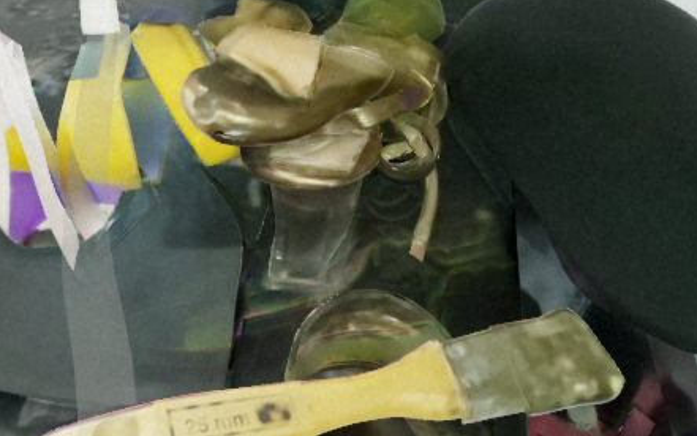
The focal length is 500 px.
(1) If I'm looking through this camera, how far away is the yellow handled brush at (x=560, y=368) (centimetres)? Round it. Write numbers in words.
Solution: fourteen centimetres
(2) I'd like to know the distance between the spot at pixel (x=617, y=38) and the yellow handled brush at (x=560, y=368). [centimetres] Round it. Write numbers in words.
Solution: twenty-six centimetres
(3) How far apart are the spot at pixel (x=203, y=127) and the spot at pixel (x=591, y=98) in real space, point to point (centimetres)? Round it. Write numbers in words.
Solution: twenty-two centimetres
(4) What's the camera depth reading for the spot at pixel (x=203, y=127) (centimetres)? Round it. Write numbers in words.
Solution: twenty centimetres
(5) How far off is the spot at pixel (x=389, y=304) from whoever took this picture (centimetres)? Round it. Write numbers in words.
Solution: sixteen centimetres
